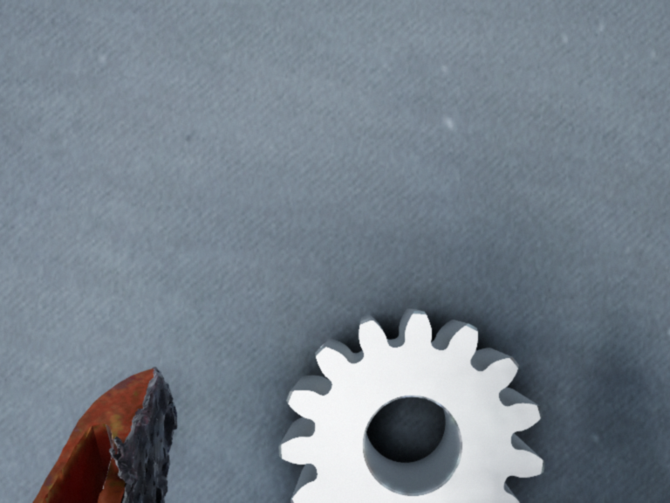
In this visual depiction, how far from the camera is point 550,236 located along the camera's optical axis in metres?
0.159

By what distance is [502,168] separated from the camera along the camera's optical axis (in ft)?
0.524

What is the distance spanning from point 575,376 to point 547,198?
34mm

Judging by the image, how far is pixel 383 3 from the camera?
16.2 centimetres

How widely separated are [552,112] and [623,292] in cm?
3.7

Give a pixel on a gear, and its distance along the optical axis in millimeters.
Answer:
[470, 477], 132 millimeters

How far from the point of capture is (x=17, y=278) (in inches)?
6.38

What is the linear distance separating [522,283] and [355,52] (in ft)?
0.180

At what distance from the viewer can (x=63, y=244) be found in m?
0.162

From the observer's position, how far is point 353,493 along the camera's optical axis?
0.434 ft

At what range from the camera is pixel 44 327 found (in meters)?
0.161

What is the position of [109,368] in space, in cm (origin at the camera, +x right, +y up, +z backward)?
(-4.3, -2.2, -16.1)

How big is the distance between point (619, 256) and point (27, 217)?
11.4cm

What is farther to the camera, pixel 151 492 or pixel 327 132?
pixel 327 132

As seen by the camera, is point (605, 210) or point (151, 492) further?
point (605, 210)

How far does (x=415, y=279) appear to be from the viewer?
0.159 m

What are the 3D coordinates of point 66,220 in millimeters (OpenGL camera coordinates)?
(-51, 6, -162)
